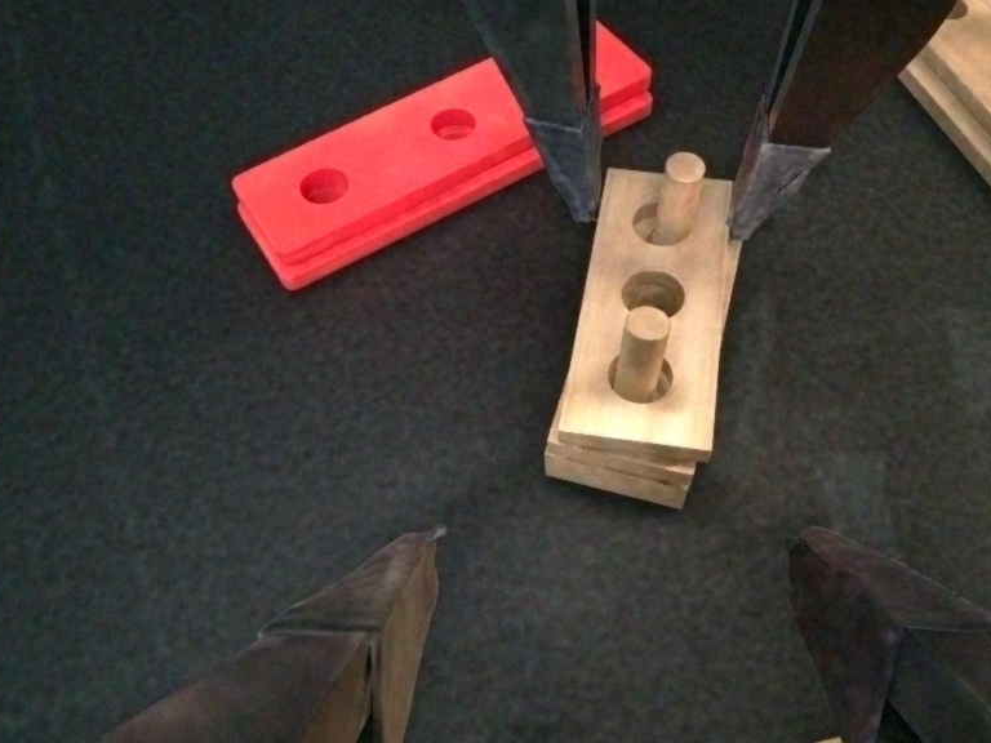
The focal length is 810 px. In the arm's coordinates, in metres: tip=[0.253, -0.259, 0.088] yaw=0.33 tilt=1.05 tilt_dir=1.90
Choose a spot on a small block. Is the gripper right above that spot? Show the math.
Small block: pixel (636, 354)
Spot straight below the gripper: (596, 628)
Offset right in the image ~ 0.006 m
Offset up in the image ~ 0.040 m
Image right, in the arm's axes = (cos(yaw), sin(yaw)) = (cos(0.33), sin(0.33)) = (0.946, 0.324)
Image up, in the arm's axes = (-sin(yaw), cos(yaw)) = (-0.324, 0.946)
Move = offset right * image right + offset up * image up = 0.006 * (0.946, 0.324) + 0.040 * (-0.324, 0.946) = (-0.007, 0.040) m
Target = tip + move = (0.253, -0.259) + (-0.007, 0.040) = (0.246, -0.219) m
Distance to move = sqrt((-0.007)**2 + 0.040**2) = 0.041 m
Lined up (within 0.02 m)? 0.041 >= 0.02, so no
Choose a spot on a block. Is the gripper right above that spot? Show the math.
Block: pixel (441, 207)
Spot straight below the gripper: (596, 628)
Offset right in the image ~ -0.036 m
Offset up in the image ~ 0.101 m
Image right, in the arm's axes = (cos(yaw), sin(yaw)) = (cos(0.33), sin(0.33)) = (0.946, 0.324)
Image up, in the arm's axes = (-sin(yaw), cos(yaw)) = (-0.324, 0.946)
Move = offset right * image right + offset up * image up = -0.036 * (0.946, 0.324) + 0.101 * (-0.324, 0.946) = (-0.067, 0.084) m
Target = tip + move = (0.253, -0.259) + (-0.067, 0.084) = (0.186, -0.175) m
Distance to move = sqrt((-0.067)**2 + 0.084**2) = 0.107 m
Lined up (within 0.02 m)? 0.107 >= 0.02, so no
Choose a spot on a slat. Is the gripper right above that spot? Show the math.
Slat: pixel (696, 354)
Spot straight below the gripper: (596, 628)
Offset right in the image ~ 0.020 m
Offset up in the image ~ 0.048 m
Image right, in the arm's axes = (cos(yaw), sin(yaw)) = (cos(0.33), sin(0.33)) = (0.946, 0.324)
Image up, in the arm's axes = (-sin(yaw), cos(yaw)) = (-0.324, 0.946)
Move = offset right * image right + offset up * image up = 0.020 * (0.946, 0.324) + 0.048 * (-0.324, 0.946) = (0.003, 0.052) m
Target = tip + move = (0.253, -0.259) + (0.003, 0.052) = (0.256, -0.207) m
Distance to move = sqrt(0.003**2 + 0.052**2) = 0.052 m
Lined up (within 0.02 m)? 0.052 >= 0.02, so no
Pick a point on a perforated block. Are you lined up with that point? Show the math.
Perforated block: pixel (380, 159)
Spot straight below the gripper: (596, 628)
Offset right in the image ~ -0.051 m
Offset up in the image ~ 0.110 m
Image right, in the arm's axes = (cos(yaw), sin(yaw)) = (cos(0.33), sin(0.33)) = (0.946, 0.324)
Image up, in the arm's axes = (-sin(yaw), cos(yaw)) = (-0.324, 0.946)
Move = offset right * image right + offset up * image up = -0.051 * (0.946, 0.324) + 0.110 * (-0.324, 0.946) = (-0.084, 0.088) m
Target = tip + move = (0.253, -0.259) + (-0.084, 0.088) = (0.169, -0.171) m
Distance to move = sqrt((-0.084)**2 + 0.088**2) = 0.122 m
Lined up (within 0.02 m)? 0.122 >= 0.02, so no
